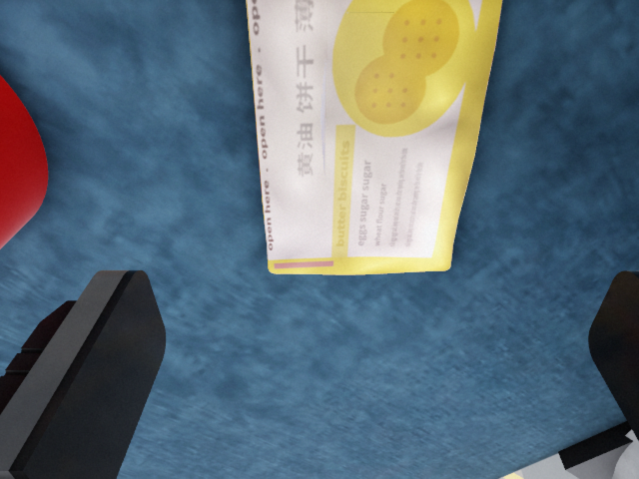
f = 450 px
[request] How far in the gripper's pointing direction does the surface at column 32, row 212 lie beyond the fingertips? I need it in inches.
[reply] 3.6 in.
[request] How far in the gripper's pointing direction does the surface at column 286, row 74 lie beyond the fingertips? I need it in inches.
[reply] 3.3 in.
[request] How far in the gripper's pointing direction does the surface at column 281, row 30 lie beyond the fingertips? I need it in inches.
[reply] 3.3 in.
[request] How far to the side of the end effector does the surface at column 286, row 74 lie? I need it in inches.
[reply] Left: 1.0 in.
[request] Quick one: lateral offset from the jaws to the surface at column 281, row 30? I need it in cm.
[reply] Left: 2.6 cm.
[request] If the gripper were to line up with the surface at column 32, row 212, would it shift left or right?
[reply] Left.
